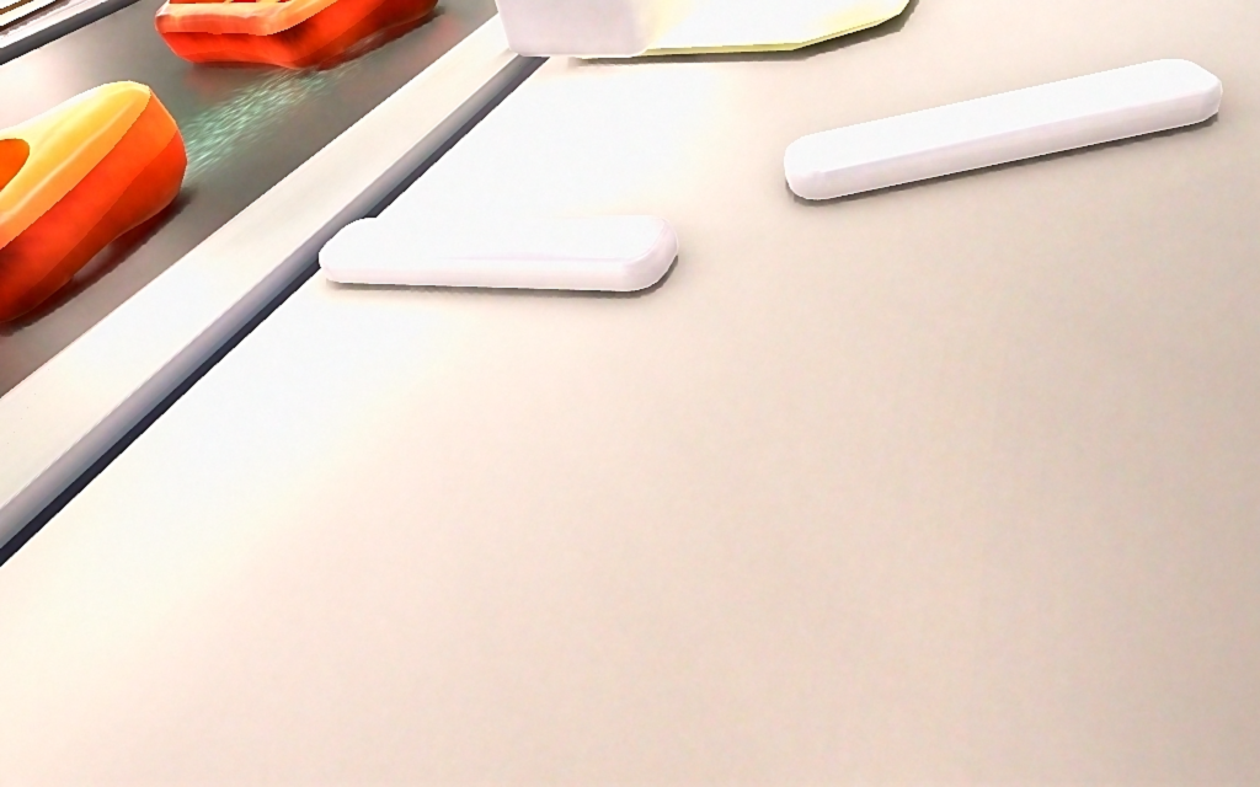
Operator: I'm curious how long the white stick at (1004, 139) is. Round it. Answer in a sentence.
Robot: From one end to the other, the white stick at (1004, 139) is roughly 9 cm.
Operator: What's the camera's distance to the white stick at (1004, 139)? Round it. Answer in a sentence.
Robot: The distance from the camera to the white stick at (1004, 139) comes out to 17 cm.
